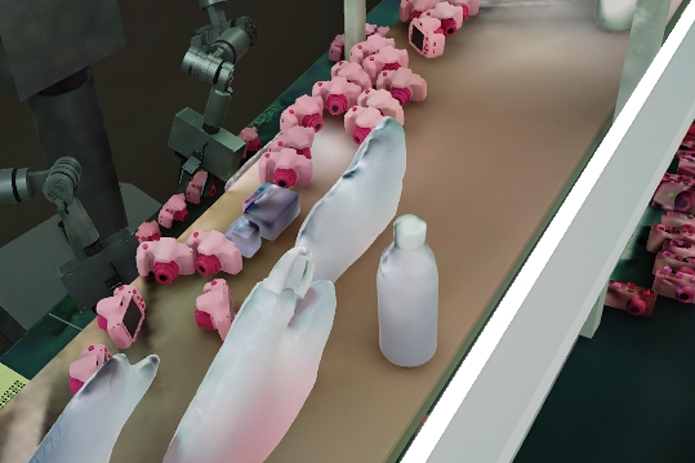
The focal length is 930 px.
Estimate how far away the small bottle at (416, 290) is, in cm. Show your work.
Physical size ~ 6.6 cm
Edges: (378, 290), (438, 290)
Size in pixels = 438 - 378 = 60 px
Depth = focal length * physical size / size in pixels = 930 * 6.6 / 60 = 102.3 cm
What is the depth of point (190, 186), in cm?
208.6
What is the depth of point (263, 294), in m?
0.945
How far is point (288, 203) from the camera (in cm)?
131.0
